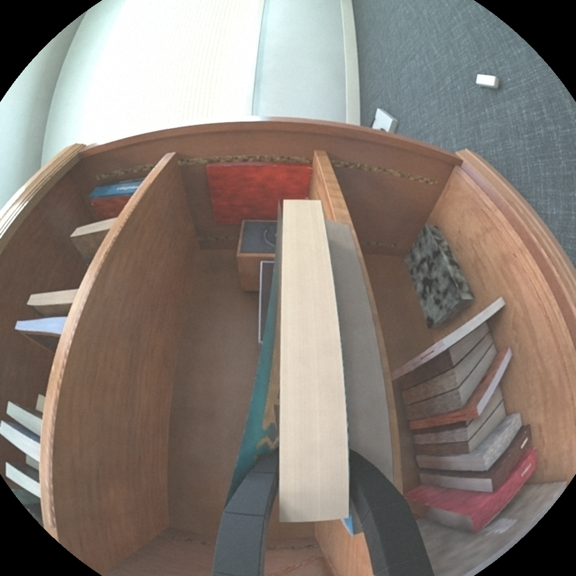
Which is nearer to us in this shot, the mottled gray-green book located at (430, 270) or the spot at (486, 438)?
spot at (486, 438)

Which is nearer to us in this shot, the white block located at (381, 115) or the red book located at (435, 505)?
red book

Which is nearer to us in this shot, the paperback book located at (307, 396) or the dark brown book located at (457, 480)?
paperback book

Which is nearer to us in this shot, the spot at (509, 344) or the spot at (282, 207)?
spot at (509, 344)

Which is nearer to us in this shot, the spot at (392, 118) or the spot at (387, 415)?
spot at (387, 415)

